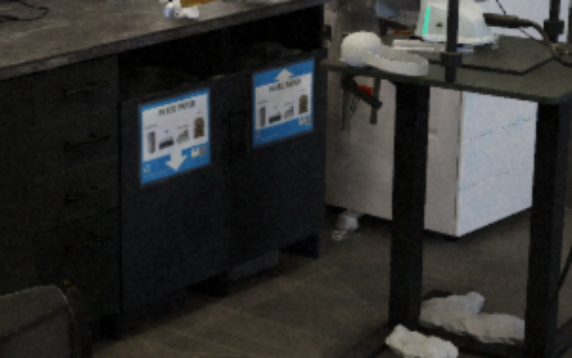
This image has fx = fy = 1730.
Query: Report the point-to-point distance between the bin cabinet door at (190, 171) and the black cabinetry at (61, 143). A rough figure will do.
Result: approx. 0.5 metres
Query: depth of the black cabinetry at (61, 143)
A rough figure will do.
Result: approx. 4.5 metres
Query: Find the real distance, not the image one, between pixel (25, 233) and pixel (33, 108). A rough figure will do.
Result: approx. 0.3 metres
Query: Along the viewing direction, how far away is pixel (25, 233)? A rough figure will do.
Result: approx. 4.4 metres
